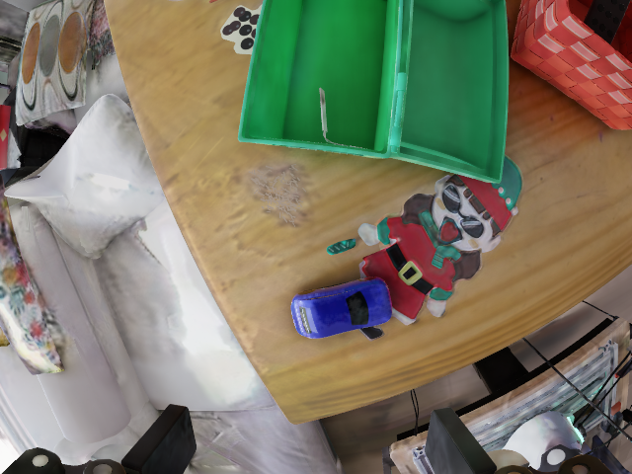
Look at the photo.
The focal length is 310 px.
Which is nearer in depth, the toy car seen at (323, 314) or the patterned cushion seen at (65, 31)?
toy car

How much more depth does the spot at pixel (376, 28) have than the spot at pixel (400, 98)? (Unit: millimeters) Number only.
49

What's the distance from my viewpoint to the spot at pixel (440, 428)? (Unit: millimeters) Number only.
80

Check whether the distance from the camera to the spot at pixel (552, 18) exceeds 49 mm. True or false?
true

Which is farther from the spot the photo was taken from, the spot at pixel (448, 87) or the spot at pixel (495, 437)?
spot at pixel (495, 437)

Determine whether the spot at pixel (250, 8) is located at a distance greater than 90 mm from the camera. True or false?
true

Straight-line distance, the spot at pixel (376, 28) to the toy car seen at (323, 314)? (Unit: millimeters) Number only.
203

